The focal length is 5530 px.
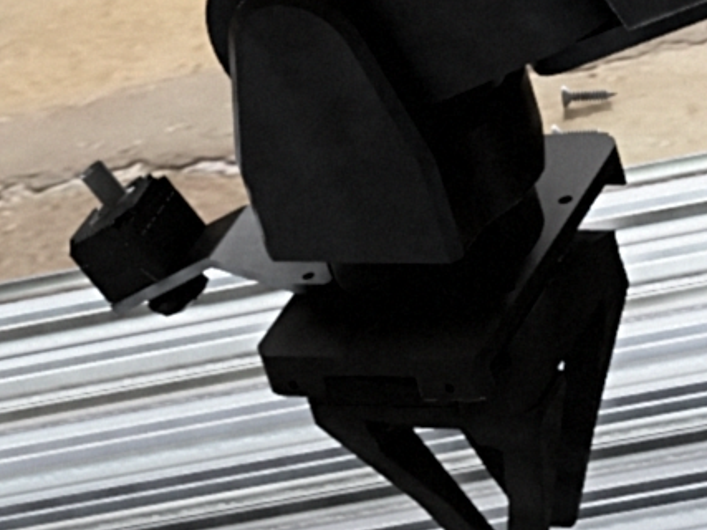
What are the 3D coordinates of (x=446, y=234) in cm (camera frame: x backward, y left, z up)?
(-138.2, -2.3, 0.8)

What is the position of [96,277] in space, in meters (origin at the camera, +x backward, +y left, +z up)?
(-1.475, 0.068, -0.003)

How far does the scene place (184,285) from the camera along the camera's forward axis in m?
1.475

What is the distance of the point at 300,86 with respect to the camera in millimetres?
1372

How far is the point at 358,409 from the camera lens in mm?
1433

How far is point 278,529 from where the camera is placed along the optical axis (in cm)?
163.8

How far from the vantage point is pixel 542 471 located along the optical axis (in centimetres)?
143.3

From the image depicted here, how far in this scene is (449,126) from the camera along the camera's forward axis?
1383 millimetres

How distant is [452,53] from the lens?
1358mm

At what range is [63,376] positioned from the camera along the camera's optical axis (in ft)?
5.768

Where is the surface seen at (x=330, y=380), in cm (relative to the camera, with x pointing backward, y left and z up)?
(-141.2, 0.6, -2.9)

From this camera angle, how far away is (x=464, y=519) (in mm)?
1464

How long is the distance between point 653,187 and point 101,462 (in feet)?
0.680

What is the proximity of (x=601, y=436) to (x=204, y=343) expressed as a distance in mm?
166
